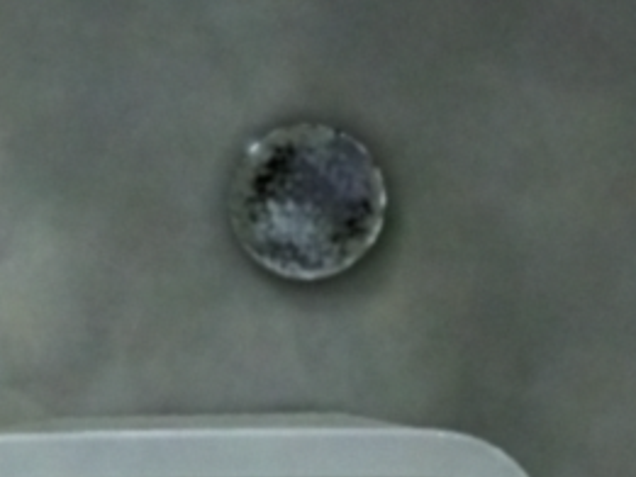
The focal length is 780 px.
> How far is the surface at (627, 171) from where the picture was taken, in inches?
14.0
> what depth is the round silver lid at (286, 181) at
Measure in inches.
12.8
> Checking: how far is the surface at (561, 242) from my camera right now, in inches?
13.7
